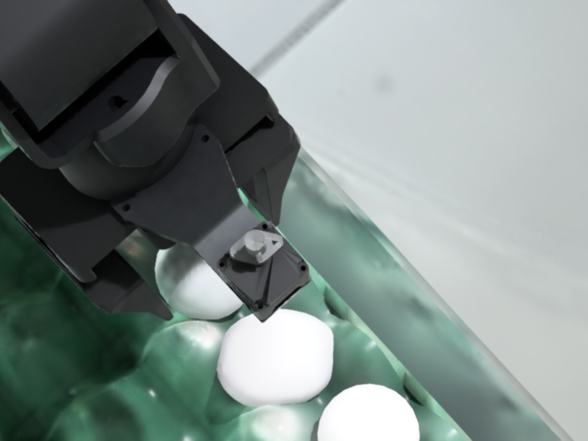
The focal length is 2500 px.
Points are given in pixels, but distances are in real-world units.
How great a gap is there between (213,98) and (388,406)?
154 mm

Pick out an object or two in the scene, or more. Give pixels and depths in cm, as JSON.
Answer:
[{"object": "egg", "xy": [302, 367], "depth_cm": 104.5}]

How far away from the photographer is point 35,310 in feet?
3.476

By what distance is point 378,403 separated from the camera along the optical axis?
1026 millimetres

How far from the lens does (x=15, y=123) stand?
0.894 m

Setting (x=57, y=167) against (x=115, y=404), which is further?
(x=115, y=404)

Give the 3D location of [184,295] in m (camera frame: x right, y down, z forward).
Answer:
(-0.046, 0.031, 1.042)

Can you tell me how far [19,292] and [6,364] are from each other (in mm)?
38

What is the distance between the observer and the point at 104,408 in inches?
40.96

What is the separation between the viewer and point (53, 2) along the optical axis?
0.876 meters

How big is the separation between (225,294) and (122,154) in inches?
5.45

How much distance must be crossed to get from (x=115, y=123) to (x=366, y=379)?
0.646 feet

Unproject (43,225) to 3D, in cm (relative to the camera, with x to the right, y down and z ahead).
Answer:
(-9.6, 0.2, 96.1)

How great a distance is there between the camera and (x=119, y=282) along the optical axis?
97.2 centimetres

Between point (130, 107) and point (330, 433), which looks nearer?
point (130, 107)

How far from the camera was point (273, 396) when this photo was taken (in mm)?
1046

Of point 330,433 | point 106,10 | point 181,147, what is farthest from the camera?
point 330,433

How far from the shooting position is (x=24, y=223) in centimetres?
98.8
